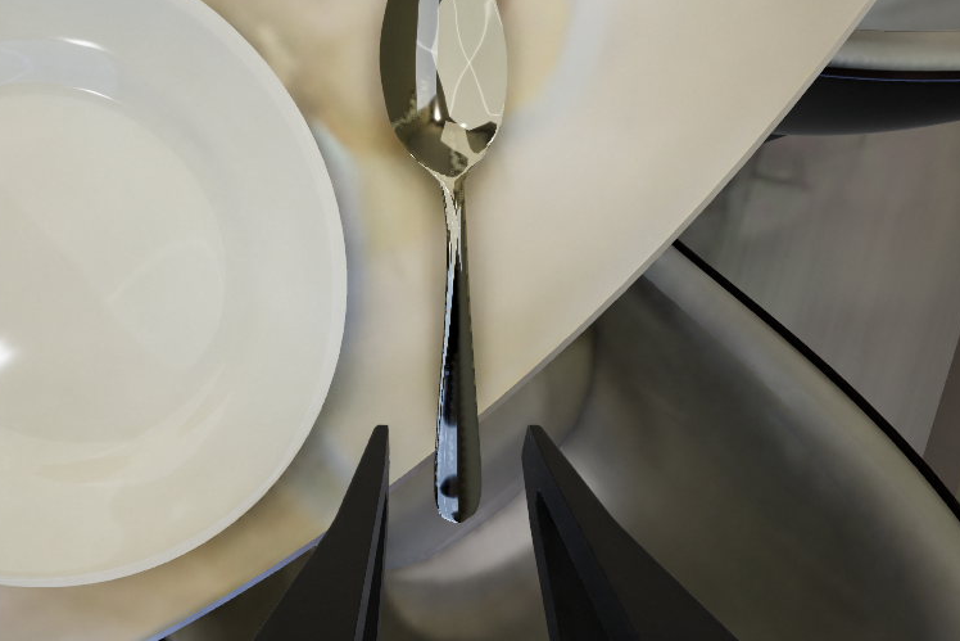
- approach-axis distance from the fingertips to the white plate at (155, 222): 2.5 in
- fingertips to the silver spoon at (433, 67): 4.7 in
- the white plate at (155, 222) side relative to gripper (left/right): left
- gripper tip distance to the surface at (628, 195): 4.1 in
